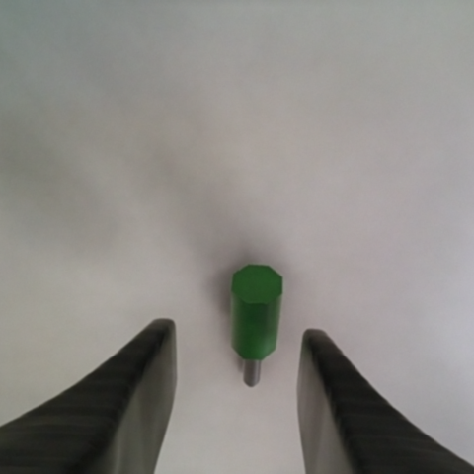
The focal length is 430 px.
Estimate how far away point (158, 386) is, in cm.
9.5
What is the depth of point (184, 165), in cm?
11.0
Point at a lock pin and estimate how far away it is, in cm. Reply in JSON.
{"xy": [260, 280], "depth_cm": 11.6}
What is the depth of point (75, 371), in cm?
15.9
